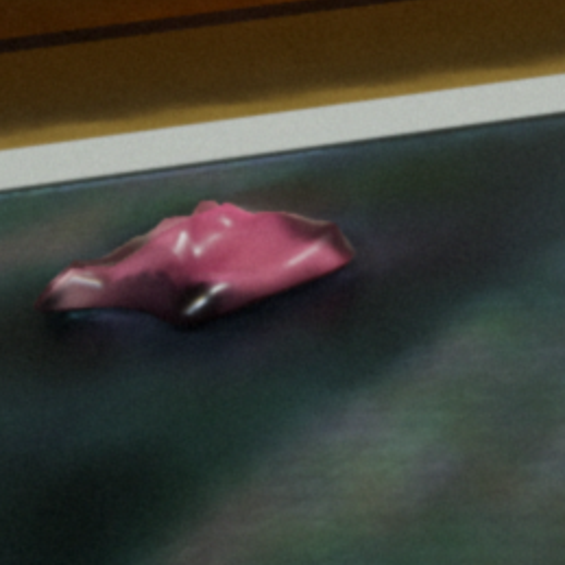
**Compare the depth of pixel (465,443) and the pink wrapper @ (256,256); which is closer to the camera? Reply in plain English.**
Pixel (465,443) is in front.

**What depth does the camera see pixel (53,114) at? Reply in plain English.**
Depth: 16.1 inches.

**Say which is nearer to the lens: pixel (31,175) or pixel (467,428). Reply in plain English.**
That's pixel (467,428).

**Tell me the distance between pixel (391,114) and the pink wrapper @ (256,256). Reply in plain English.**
I get 4.6 inches.

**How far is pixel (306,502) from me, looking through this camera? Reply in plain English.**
Its depth is about 7.8 inches.

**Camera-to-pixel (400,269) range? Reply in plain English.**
Approximately 10.7 inches.

